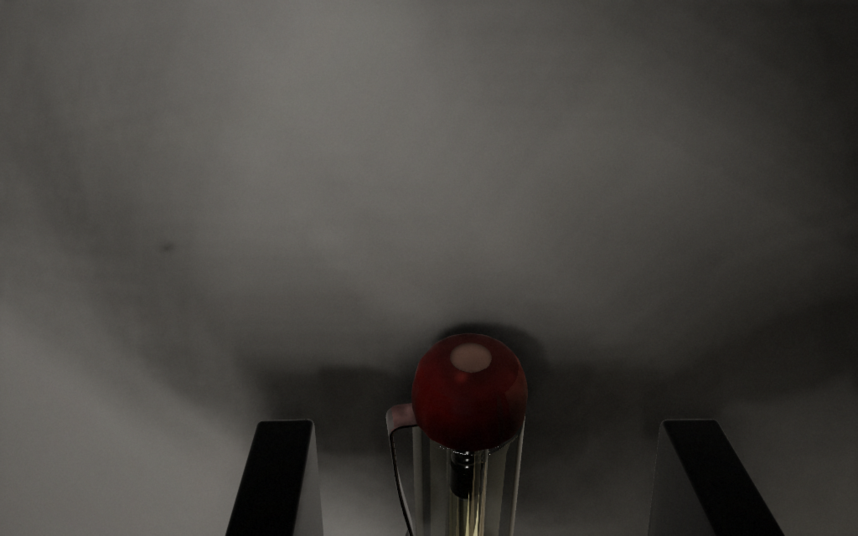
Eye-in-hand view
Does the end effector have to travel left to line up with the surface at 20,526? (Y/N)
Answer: Y
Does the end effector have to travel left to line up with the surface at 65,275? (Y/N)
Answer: Y
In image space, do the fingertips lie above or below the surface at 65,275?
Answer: In the shot, the fingertips are below the surface at 65,275.
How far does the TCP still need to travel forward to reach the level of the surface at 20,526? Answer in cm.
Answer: Roughly 2.2 centimetres.
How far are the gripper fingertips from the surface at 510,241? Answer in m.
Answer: 0.032 metres, roughly.
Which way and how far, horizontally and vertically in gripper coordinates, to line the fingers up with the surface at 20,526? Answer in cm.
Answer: Move the gripper 7.8 centimetres to the left and 2.8 centimetres down.
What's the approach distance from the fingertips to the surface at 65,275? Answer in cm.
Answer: Roughly 0.8 centimetres ahead of the tips.
